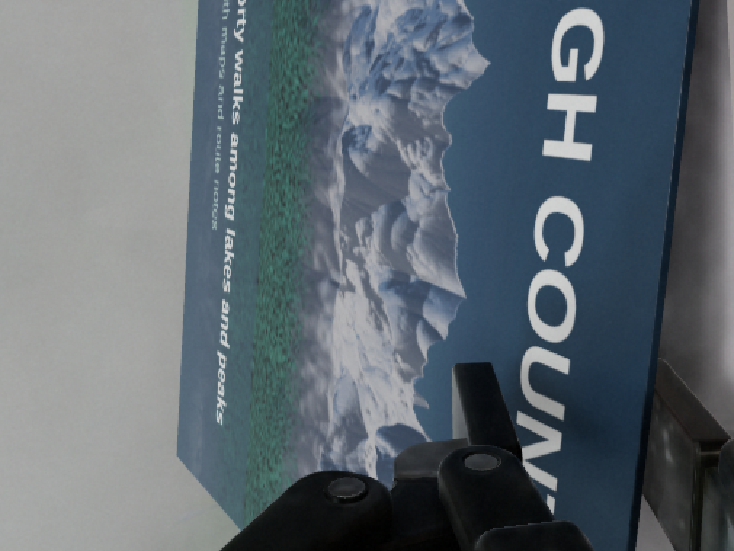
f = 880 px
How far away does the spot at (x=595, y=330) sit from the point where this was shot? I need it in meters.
~0.156 m
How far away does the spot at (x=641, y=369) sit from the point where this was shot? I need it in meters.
~0.147 m
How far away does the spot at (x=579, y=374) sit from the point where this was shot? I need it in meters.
~0.160 m
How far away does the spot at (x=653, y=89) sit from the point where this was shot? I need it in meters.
~0.142 m
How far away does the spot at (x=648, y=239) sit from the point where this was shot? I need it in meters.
~0.144 m
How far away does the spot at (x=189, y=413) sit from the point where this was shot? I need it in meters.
~0.350 m
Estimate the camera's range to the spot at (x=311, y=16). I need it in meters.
~0.250 m
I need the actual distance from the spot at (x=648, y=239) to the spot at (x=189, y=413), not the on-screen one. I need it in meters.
~0.243 m
